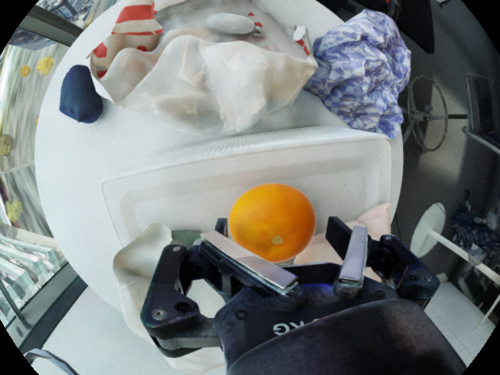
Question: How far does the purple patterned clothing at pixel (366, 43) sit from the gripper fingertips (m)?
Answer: 0.320 m

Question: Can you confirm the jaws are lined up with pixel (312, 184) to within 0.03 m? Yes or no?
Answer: No

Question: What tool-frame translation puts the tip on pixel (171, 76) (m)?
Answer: 0.111 m to the left, 0.147 m up, 0.061 m forward

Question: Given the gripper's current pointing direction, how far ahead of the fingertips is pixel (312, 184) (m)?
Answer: 0.036 m

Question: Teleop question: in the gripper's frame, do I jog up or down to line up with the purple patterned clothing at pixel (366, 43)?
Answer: Up

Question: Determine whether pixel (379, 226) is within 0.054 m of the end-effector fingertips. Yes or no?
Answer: No

